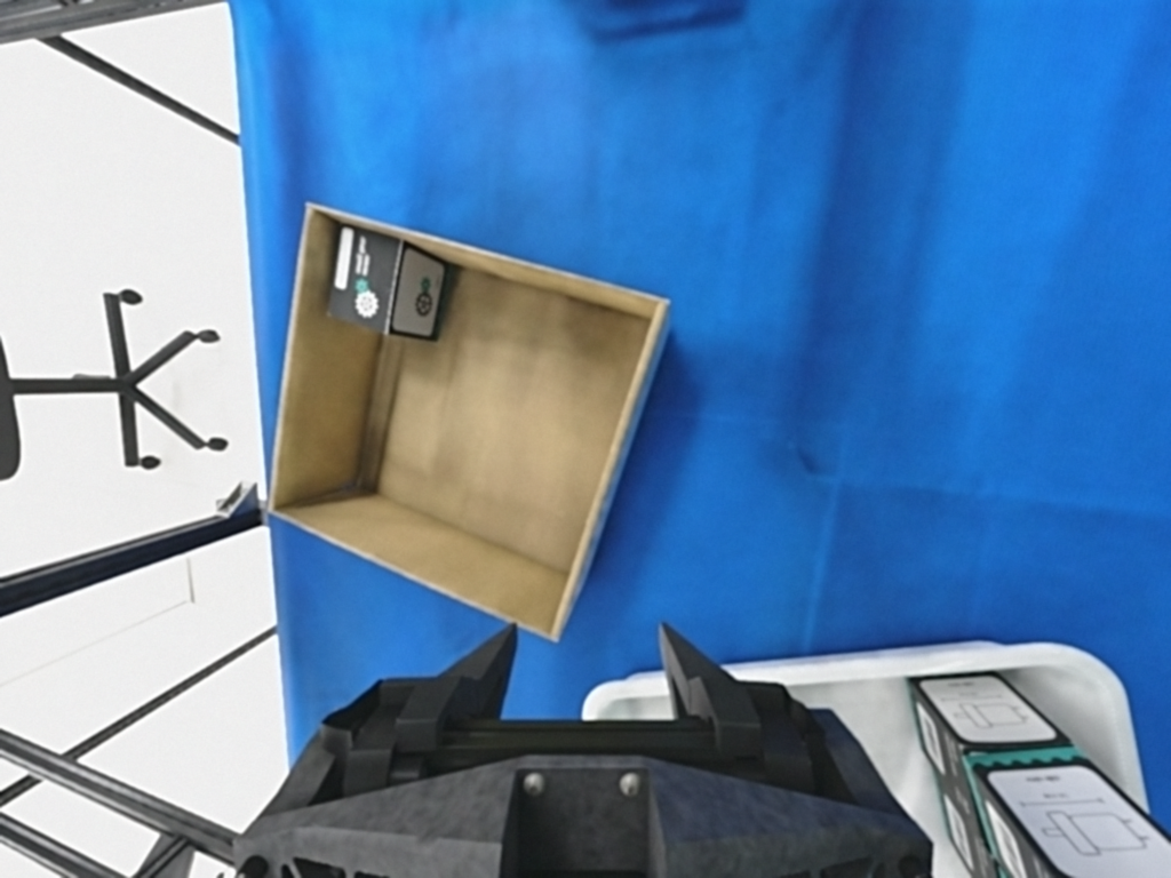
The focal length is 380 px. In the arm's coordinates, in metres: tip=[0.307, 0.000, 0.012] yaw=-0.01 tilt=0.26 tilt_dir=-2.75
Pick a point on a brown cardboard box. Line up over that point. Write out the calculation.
Brown cardboard box: at (508, 497)
Spot straight below the gripper: (619, 549)
Gap right in the image ≈ -0.088 m
Gap up in the image ≈ 0.035 m
Image right, in the arm's axes = (cos(yaw), sin(yaw)) = (cos(-0.01), sin(-0.01)) = (1.000, -0.010)
Image up, in the arm's axes = (-sin(yaw), cos(yaw)) = (0.010, 1.000)
Move = gap right * image right + gap up * image up = -0.088 * (1.000, -0.010) + 0.035 * (0.010, 1.000) = (-0.088, 0.036) m
New position = tip + move = (0.307, 0.000) + (-0.088, 0.036) = (0.219, 0.036) m
Length of the move = sqrt((-0.088)^2 + 0.036^2) = 0.095 m
Lined up already (within 0.02 m)? 0.095 >= 0.02, so no
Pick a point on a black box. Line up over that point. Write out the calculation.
Black box: at (387, 274)
Spot straight below the gripper: (619, 549)
Gap right in the image ≈ -0.139 m
Gap up in the image ≈ 0.192 m
Image right, in the arm's axes = (cos(yaw), sin(yaw)) = (cos(-0.01), sin(-0.01)) = (1.000, -0.010)
Image up, in the arm's axes = (-sin(yaw), cos(yaw)) = (0.010, 1.000)
Move = gap right * image right + gap up * image up = -0.139 * (1.000, -0.010) + 0.192 * (0.010, 1.000) = (-0.137, 0.193) m
New position = tip + move = (0.307, 0.000) + (-0.137, 0.193) = (0.170, 0.193) m
Length of the move = sqrt((-0.137)^2 + 0.193^2) = 0.237 m
Lined up already (within 0.02 m)? 0.237 >= 0.02, so no
